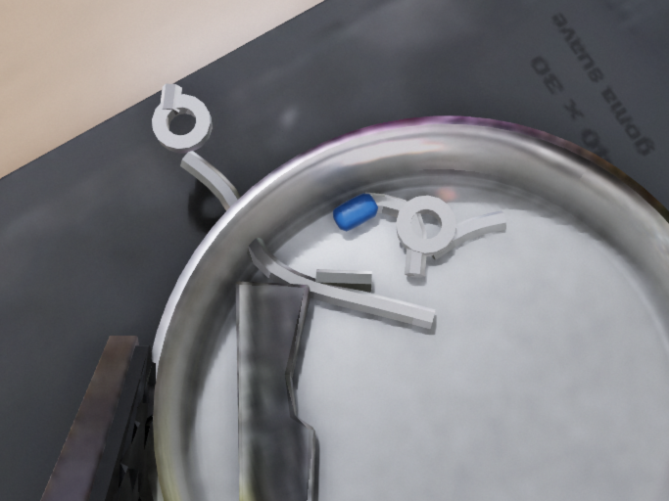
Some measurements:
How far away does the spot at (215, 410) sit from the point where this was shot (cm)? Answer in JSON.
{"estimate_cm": 17.3}
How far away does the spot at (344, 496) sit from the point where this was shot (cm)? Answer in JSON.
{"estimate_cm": 16.9}
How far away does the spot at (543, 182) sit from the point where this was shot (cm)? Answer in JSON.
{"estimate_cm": 17.6}
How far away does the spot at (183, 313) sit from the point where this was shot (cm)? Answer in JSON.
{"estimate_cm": 16.3}
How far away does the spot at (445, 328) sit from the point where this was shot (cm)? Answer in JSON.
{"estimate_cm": 17.5}
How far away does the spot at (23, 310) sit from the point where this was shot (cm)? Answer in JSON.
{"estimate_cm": 20.1}
